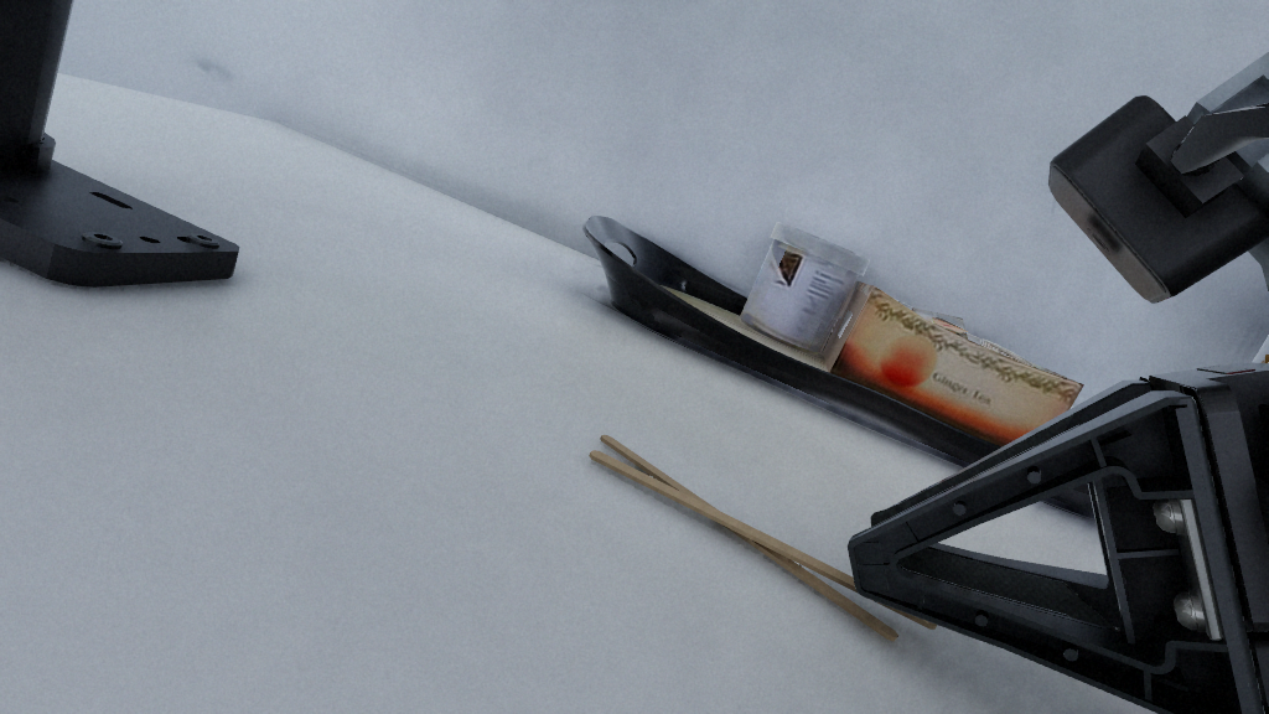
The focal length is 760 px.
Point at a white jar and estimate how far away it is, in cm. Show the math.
Pixel: (788, 289)
Opposite edges: (755, 280), (838, 316)
Apparent span = sqrt((838 - 755)^2 + (316 - 280)^2) = 90 px
Actual span: about 8.0 cm
Depth = focal length * actual span / apparent span = 760 * 8.0 / 90 = 67.6 cm
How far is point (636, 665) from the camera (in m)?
0.15
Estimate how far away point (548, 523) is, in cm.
18.6
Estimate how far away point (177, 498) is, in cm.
13.8
